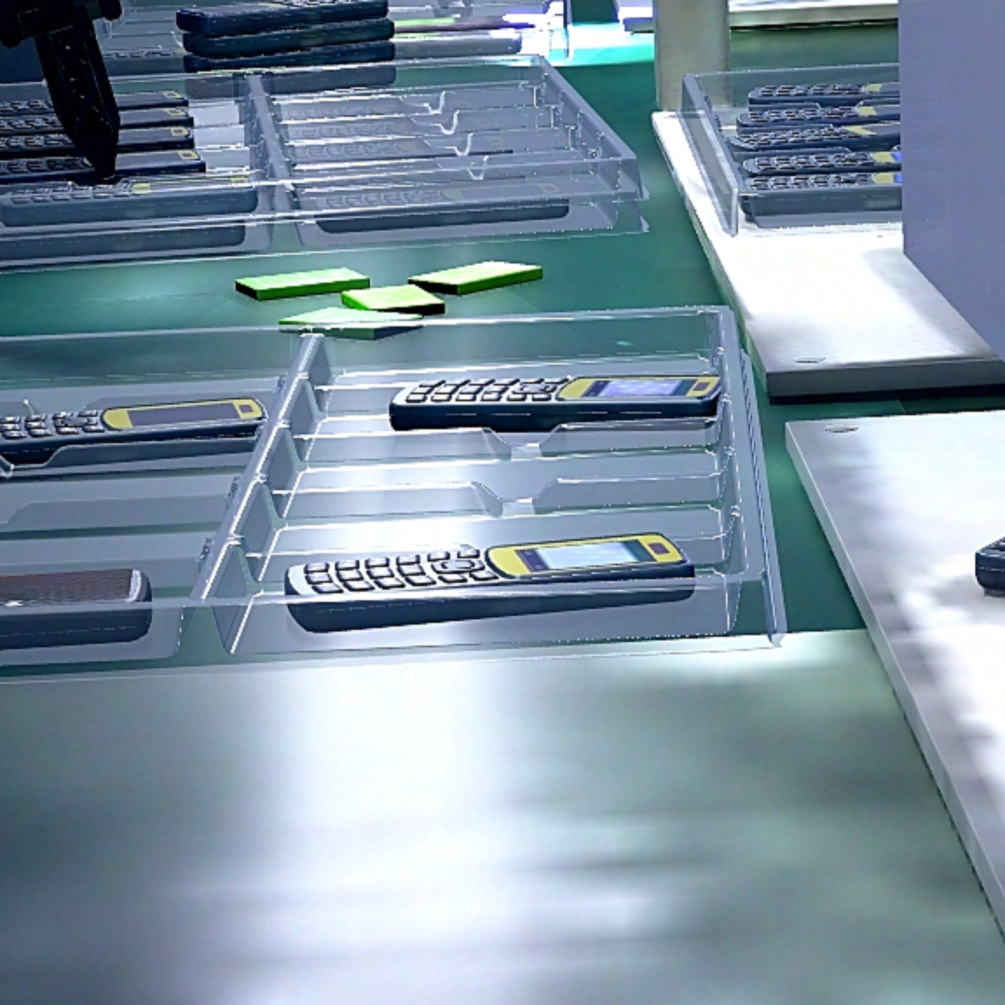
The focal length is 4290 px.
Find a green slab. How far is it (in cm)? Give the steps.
Location: (273, 292)
Edge pixels: (237, 291), (367, 277)
Size in pixels = sqrt((367 - 237)^2 + (291 - 277)^2) = 131 px
Actual size ≈ 5.9 cm
Distance = focal length * actual size / size in pixels = 4290 * 5.9 / 131 = 193.2 cm
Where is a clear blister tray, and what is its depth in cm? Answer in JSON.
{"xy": [150, 252], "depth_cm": 201.6}
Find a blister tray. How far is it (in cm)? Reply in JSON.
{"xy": [388, 123], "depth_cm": 230.6}
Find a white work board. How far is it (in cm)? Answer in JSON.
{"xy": [840, 330], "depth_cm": 169.2}
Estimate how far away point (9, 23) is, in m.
2.122
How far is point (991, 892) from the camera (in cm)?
99.1
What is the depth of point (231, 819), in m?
1.104
